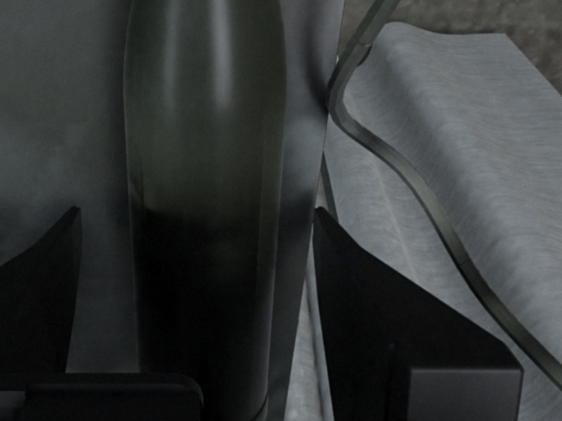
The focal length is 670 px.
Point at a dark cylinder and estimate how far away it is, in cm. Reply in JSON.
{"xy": [183, 270], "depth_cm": 16.1}
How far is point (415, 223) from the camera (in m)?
0.813
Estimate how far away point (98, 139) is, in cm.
18.9
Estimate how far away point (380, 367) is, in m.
0.131
